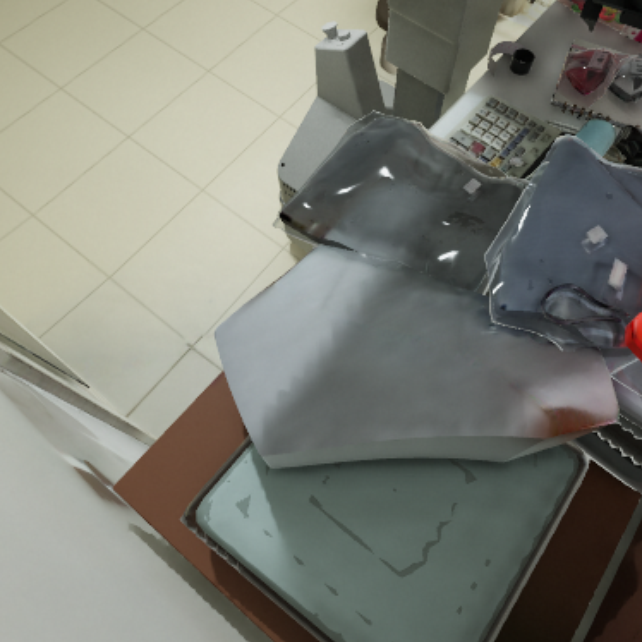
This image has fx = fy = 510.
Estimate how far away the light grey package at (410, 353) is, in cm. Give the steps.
Real size ≈ 32.5 cm
Edge pixels: (219, 359), (596, 348)
Size in pixels = √((596 − 219)² + (359 − 348)²) = 377 px
Distance from the camera = focal length × real size ÷ size in pixels = 510 × 32.5 ÷ 377 = 44.0 cm
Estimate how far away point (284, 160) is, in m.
1.387
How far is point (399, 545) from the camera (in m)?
0.435
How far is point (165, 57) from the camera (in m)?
2.056
